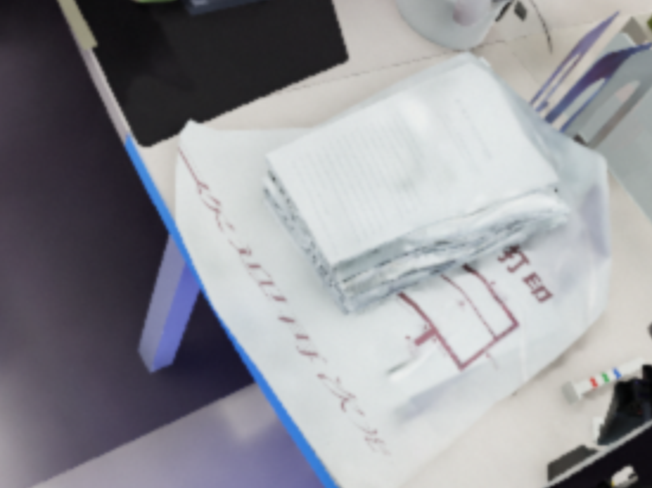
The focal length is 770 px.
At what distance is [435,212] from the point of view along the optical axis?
2.505 ft

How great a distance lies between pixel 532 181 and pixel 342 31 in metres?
0.34

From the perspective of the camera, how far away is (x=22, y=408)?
1.32 metres

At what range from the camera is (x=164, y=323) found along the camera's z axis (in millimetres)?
1263

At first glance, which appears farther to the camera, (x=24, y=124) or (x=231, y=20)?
(x=24, y=124)

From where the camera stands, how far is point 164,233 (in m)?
1.61

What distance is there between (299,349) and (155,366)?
78.5 cm

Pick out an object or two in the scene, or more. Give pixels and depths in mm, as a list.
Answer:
- white bag (515, 302): 802 mm

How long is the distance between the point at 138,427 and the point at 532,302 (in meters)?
0.85

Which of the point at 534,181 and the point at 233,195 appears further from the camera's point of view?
the point at 534,181

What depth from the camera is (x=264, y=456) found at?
4.690 ft

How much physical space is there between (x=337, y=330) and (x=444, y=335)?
0.365 ft

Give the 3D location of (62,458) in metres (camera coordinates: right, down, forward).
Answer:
(-0.478, 0.384, 1.296)

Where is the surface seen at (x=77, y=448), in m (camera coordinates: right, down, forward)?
(-0.455, 0.370, 1.315)

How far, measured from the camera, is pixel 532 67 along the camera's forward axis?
1.09m

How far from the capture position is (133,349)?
57.18 inches

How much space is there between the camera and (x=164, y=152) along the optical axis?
0.79 meters

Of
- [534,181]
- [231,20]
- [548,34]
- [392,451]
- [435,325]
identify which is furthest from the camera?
[548,34]
